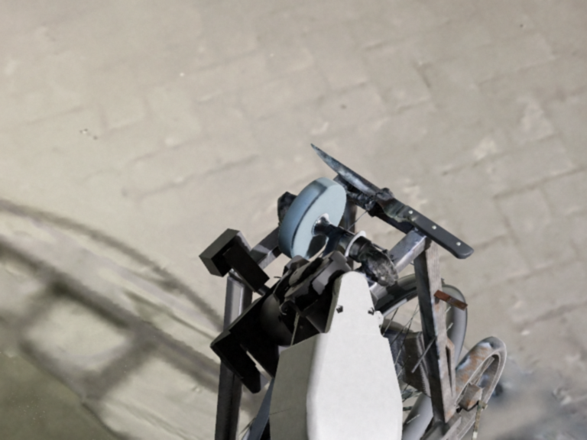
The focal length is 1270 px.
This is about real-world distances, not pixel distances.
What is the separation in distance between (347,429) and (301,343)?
0.089 meters

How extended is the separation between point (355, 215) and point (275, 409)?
72.3cm

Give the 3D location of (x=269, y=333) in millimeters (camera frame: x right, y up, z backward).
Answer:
(-23, -109, -1222)

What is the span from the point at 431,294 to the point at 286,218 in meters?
0.285

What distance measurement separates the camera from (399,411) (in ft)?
3.543

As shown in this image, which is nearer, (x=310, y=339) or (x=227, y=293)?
(x=310, y=339)

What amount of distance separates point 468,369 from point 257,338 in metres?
1.151

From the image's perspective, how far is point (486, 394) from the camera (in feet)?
8.206

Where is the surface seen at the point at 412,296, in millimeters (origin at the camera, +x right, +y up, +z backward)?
(173, -112, -1848)

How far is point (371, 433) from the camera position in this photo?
1064mm

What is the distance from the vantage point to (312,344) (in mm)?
1074

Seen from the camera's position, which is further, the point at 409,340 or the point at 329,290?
the point at 409,340

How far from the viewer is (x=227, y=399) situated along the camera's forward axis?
1.828 m

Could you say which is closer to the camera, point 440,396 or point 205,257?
point 205,257

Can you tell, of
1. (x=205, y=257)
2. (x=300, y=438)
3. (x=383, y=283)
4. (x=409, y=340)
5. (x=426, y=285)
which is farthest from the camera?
(x=409, y=340)

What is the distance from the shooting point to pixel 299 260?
3.811ft

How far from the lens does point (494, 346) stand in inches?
93.18

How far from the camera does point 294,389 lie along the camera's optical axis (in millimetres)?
1082

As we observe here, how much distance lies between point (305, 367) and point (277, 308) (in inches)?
4.56

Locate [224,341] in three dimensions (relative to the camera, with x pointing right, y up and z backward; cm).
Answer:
(-6.7, -11.9, -123.4)

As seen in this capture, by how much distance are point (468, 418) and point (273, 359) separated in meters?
1.340

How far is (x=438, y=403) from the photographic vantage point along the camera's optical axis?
79.23 inches

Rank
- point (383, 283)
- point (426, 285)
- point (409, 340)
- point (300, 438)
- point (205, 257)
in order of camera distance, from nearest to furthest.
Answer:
1. point (300, 438)
2. point (205, 257)
3. point (383, 283)
4. point (426, 285)
5. point (409, 340)
